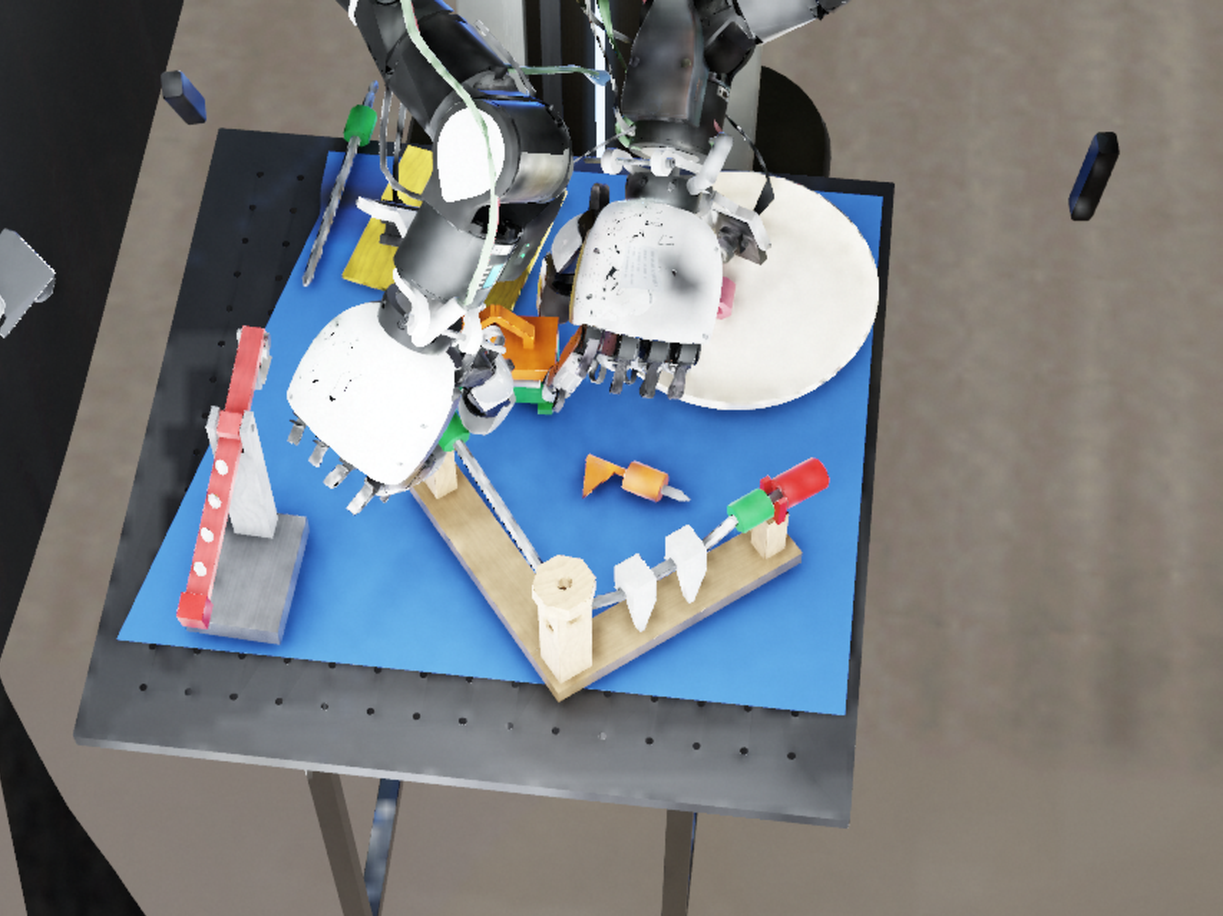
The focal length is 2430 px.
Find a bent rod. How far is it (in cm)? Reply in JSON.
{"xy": [741, 512], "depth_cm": 152.5}
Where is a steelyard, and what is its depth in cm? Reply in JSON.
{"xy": [225, 568], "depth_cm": 159.7}
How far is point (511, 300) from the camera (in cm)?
171.1
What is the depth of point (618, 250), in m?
1.529
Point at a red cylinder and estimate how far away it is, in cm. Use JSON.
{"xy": [807, 473], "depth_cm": 153.6}
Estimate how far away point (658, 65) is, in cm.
152.3
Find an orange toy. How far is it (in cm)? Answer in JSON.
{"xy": [635, 483], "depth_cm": 162.0}
